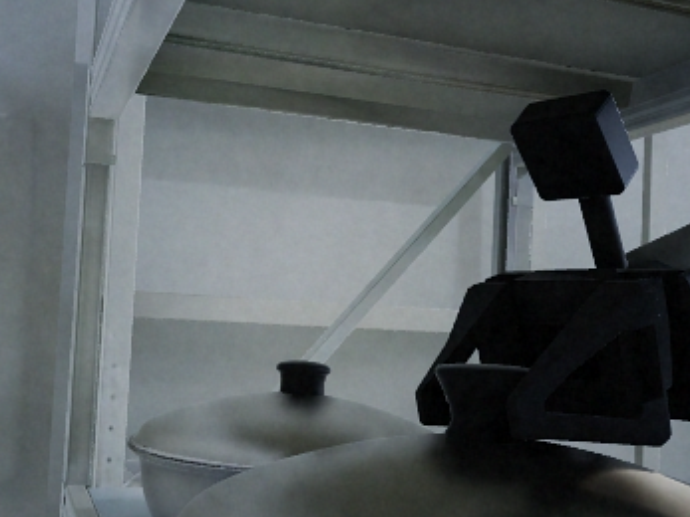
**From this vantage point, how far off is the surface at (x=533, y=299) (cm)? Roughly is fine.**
Roughly 39 cm.

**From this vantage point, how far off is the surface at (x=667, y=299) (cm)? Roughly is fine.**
Roughly 37 cm.

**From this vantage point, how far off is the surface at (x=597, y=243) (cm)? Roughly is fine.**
Roughly 40 cm.

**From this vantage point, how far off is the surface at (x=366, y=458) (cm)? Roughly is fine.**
Roughly 31 cm.

